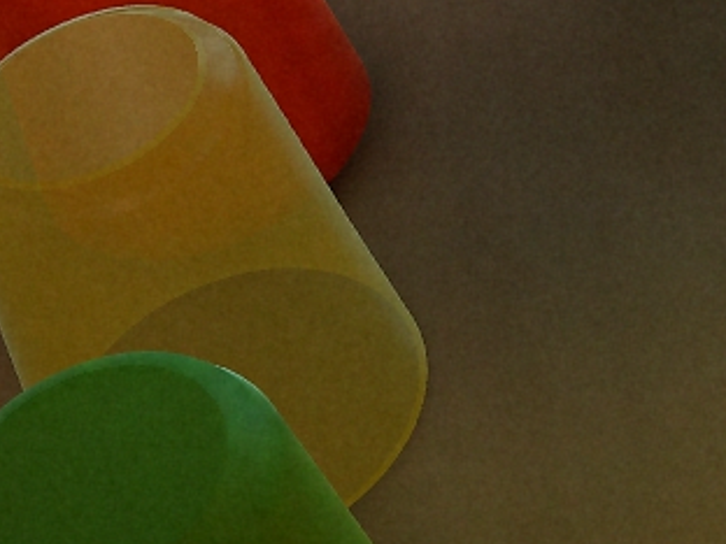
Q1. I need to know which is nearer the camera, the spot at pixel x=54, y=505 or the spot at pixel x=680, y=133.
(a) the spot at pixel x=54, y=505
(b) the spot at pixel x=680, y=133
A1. a

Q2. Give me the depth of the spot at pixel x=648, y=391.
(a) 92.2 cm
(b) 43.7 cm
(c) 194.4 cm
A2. b

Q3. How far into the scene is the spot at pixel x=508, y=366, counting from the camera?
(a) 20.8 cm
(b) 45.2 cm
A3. b

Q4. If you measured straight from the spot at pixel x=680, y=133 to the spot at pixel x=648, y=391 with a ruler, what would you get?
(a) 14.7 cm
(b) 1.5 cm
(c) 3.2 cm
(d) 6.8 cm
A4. d

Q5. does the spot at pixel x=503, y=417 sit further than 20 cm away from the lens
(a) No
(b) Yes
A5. b

